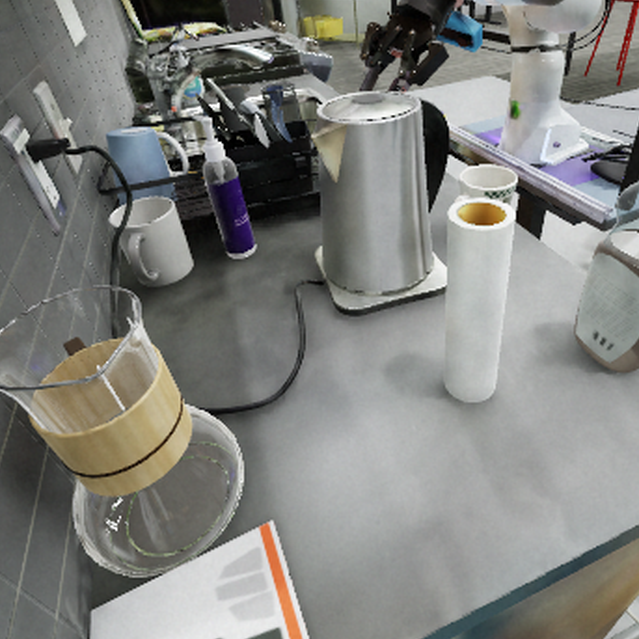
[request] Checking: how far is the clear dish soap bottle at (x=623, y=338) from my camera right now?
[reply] approximately 448 mm
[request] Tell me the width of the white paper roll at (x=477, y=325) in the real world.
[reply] approximately 50 mm
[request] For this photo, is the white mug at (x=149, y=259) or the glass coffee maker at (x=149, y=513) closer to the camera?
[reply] the glass coffee maker
